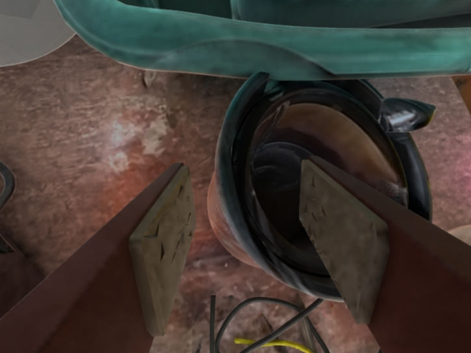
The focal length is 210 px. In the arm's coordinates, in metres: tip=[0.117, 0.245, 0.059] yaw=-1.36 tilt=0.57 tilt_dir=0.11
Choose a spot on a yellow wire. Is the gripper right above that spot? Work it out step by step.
Yellow wire: pixel (291, 344)
Spot straight below the gripper: (245, 194)
Offset right in the picture: about 0.031 m
Offset up in the picture: about -0.088 m
Picture right, in the arm's axes = (cos(yaw), sin(yaw)) = (cos(-1.36), sin(-1.36)) = (0.209, -0.978)
Picture up, in the arm's axes = (-sin(yaw), cos(yaw)) = (0.978, 0.209)
Move = offset right * picture right + offset up * picture up = 0.031 * (0.209, -0.978) + (-0.088) * (0.978, 0.209) = (-0.080, -0.049) m
Goal = tip + move = (0.117, 0.245) + (-0.080, -0.049) = (0.037, 0.196) m
Distance to move = sqrt((-0.080)^2 + (-0.049)^2) = 0.094 m
Lined up (within 0.02 m)? 0.094 >= 0.02, so no
